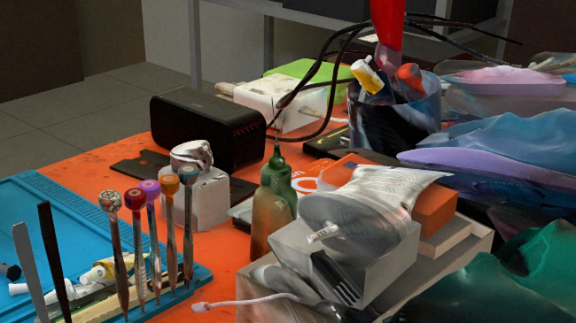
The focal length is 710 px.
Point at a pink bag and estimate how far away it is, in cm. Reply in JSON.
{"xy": [479, 82], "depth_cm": 62.8}
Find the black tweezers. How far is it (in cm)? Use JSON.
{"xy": [50, 245], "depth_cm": 46.9}
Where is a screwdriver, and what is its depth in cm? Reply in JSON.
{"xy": [136, 196], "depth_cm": 48.9}
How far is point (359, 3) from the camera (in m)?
2.077
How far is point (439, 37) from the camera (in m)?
0.698
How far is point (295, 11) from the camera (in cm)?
224.7
